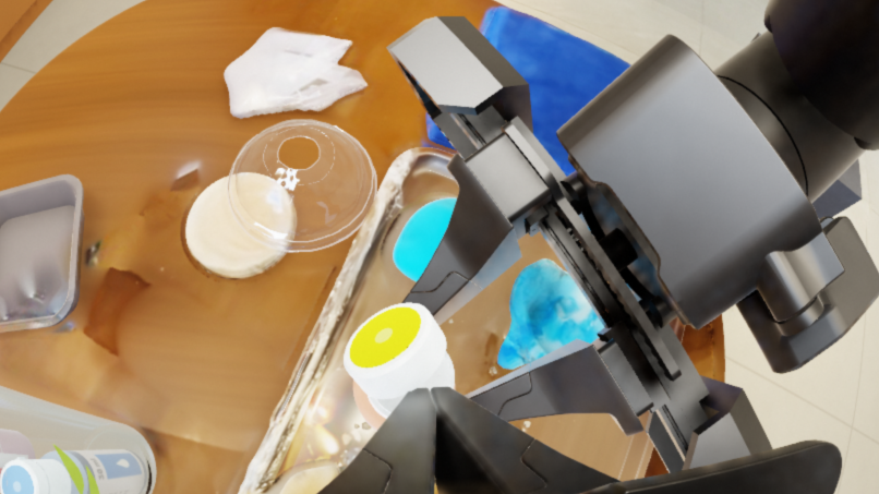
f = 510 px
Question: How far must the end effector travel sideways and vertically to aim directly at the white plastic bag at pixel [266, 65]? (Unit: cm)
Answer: left 8.6 cm / up 11.6 cm

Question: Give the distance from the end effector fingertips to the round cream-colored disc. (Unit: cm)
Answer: roughly 22.8 cm

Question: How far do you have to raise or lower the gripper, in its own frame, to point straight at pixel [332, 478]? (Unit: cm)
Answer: down 10.0 cm

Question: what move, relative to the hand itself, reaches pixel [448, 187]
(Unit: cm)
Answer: right 3.4 cm / up 3.3 cm / forward 21.2 cm

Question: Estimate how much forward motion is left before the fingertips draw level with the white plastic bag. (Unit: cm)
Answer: roughly 25.5 cm

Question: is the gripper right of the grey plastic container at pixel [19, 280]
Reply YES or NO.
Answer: YES

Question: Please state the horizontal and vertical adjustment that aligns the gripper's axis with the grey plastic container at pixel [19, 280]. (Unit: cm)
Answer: left 25.7 cm / down 1.9 cm

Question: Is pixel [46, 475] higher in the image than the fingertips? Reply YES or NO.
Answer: NO

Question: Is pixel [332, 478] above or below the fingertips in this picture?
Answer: below

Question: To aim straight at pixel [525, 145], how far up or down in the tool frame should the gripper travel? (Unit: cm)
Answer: up 5.7 cm

